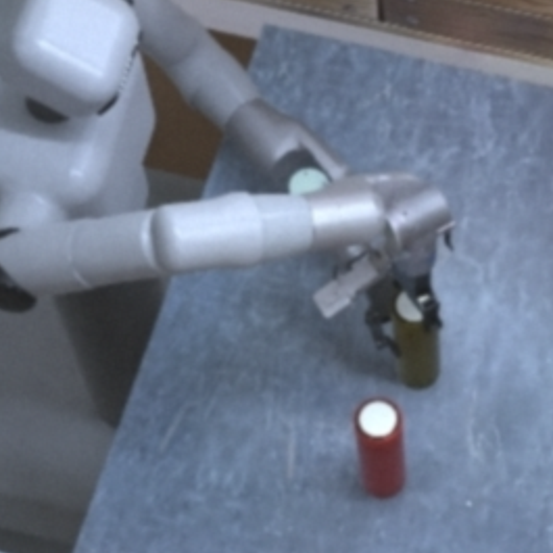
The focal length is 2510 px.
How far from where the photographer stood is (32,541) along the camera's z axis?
4373 millimetres

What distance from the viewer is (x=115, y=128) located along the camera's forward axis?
3.321 metres

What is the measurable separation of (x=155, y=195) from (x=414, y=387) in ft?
3.744

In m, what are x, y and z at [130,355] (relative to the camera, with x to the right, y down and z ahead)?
(-0.227, 0.123, 3.892)

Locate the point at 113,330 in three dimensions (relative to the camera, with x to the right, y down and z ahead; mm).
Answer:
(-246, 82, 3798)

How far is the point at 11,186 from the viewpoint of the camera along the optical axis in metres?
3.289

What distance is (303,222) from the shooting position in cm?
312.2

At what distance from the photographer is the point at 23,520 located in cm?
424.9

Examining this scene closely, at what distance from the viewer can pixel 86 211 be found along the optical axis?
3.313 m

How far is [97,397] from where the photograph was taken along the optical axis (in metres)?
4.079

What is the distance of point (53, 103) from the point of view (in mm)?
3174

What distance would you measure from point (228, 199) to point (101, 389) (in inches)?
38.89
